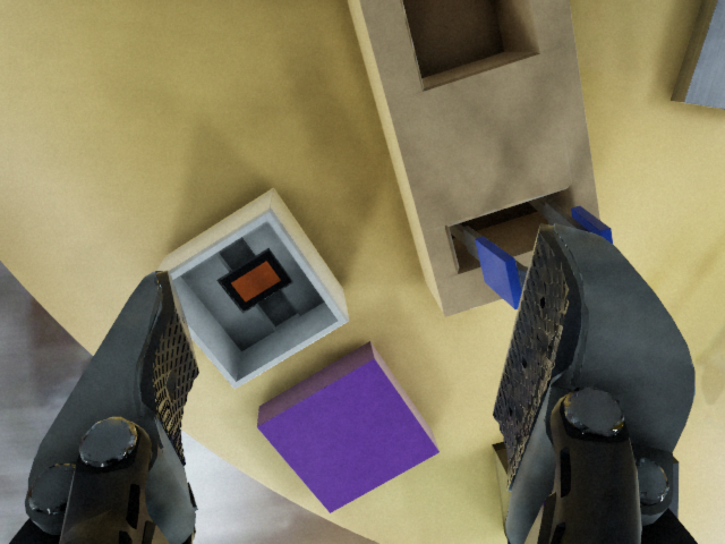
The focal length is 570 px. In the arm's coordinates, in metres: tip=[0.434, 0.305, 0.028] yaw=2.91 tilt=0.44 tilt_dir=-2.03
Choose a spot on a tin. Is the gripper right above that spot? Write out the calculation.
Tin: at (315, 308)
Going straight down, the gripper lands at: (325, 166)
Offset right in the picture ≈ -0.009 m
Offset up in the picture ≈ -0.062 m
Picture right, in the arm's axes = (cos(yaw), sin(yaw)) = (cos(2.91), sin(2.91)) = (-0.973, 0.230)
Picture up, in the arm's axes = (-sin(yaw), cos(yaw)) = (-0.230, -0.973)
Move = offset right × picture right + offset up × picture up = -0.009 × (-0.973, 0.230) + (-0.062) × (-0.230, -0.973) = (0.023, 0.058) m
Target = tip + move = (0.434, 0.305) + (0.023, 0.058) = (0.457, 0.363) m
Length of the move = √(0.023² + 0.058²) = 0.062 m
Lined up (within 0.02 m)? 0.062 ≥ 0.02, so no
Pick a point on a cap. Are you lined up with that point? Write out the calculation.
Cap: at (350, 417)
Going straight down, the gripper lands at: (325, 166)
Offset right in the picture ≈ 0.004 m
Offset up in the picture ≈ -0.118 m
Picture right, in the arm's axes = (cos(yaw), sin(yaw)) = (cos(2.91), sin(2.91)) = (-0.973, 0.230)
Picture up, in the arm's axes = (-sin(yaw), cos(yaw)) = (-0.230, -0.973)
Move = offset right × picture right + offset up × picture up = 0.004 × (-0.973, 0.230) + (-0.118) × (-0.230, -0.973) = (0.023, 0.116) m
Target = tip + move = (0.434, 0.305) + (0.023, 0.116) = (0.457, 0.421) m
Length of the move = √(0.023² + 0.116²) = 0.118 m
Lined up (within 0.02 m)? 0.118 ≥ 0.02, so no
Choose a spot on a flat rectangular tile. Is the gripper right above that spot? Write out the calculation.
Flat rectangular tile: at (255, 283)
Going straight down, the gripper lands at: (325, 166)
Offset right in the picture ≈ -0.034 m
Offset up in the picture ≈ -0.047 m
Picture right, in the arm's axes = (cos(yaw), sin(yaw)) = (cos(2.91), sin(2.91)) = (-0.973, 0.230)
Picture up, in the arm's axes = (-sin(yaw), cos(yaw)) = (-0.230, -0.973)
Move = offset right × picture right + offset up × picture up = -0.034 × (-0.973, 0.230) + (-0.047) × (-0.230, -0.973) = (0.044, 0.038) m
Target = tip + move = (0.434, 0.305) + (0.044, 0.038) = (0.478, 0.343) m
Length of the move = √(0.044² + 0.038²) = 0.058 m
Lined up (within 0.02 m)? 0.058 ≥ 0.02, so no
